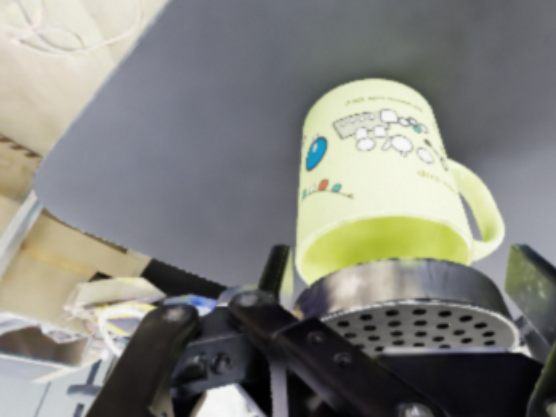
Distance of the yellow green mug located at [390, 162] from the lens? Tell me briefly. The yellow green mug located at [390, 162] sits about 170 mm away.
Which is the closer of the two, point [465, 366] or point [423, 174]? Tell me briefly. Point [465, 366] is nearer the lens.
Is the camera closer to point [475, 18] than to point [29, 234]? yes
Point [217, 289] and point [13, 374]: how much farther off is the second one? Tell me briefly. By about 360 mm.
